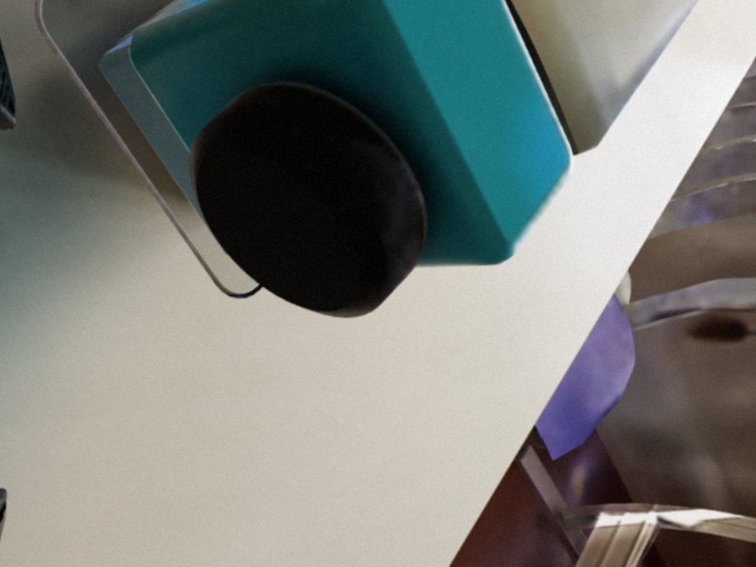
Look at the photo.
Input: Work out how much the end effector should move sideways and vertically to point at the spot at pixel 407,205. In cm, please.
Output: Right 8.4 centimetres and up 2.8 centimetres.
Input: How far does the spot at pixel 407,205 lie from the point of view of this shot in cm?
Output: 25.3 centimetres.
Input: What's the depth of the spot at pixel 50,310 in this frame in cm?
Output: 40.1 centimetres.
